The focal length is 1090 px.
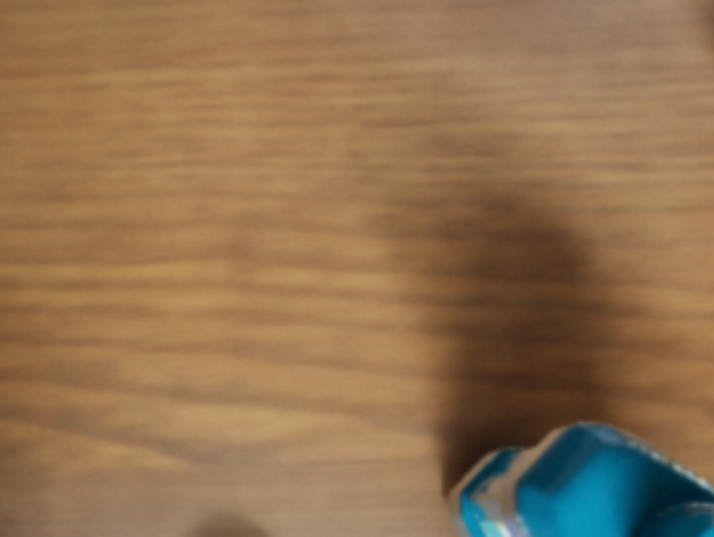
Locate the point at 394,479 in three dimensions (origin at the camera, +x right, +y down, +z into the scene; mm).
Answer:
(11, 68, 357)

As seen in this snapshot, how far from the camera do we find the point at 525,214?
1.239 feet

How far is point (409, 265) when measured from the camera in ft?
1.222

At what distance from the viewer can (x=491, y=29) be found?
392mm

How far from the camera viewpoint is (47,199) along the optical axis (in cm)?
37.3

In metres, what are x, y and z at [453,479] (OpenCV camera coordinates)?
(0.030, 0.067, 0.358)

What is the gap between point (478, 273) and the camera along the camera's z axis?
1.223 ft

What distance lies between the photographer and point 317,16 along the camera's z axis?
15.40 inches

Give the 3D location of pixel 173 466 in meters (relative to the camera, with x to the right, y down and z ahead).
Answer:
(-0.060, 0.065, 0.355)

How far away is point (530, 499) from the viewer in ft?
0.752

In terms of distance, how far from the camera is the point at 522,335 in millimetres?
369

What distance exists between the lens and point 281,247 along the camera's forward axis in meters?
0.372
